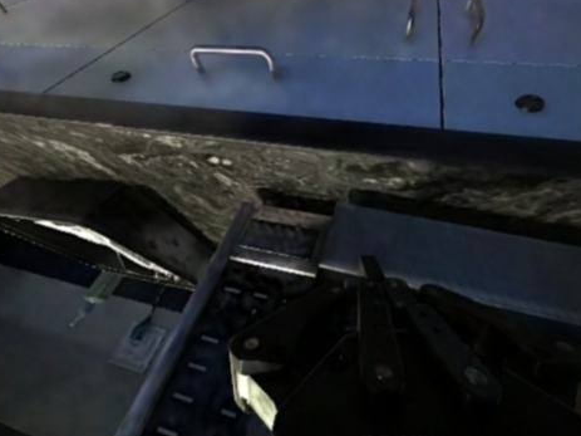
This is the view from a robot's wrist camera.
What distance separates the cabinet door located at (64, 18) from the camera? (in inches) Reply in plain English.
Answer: The scene depth at the cabinet door located at (64, 18) is 22.5in.
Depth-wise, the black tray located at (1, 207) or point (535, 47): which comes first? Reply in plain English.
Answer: Comparing the black tray located at (1, 207) and point (535, 47), the smaller distance from the camera belongs to point (535, 47).
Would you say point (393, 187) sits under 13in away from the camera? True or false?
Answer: True
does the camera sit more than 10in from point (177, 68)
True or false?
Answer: True
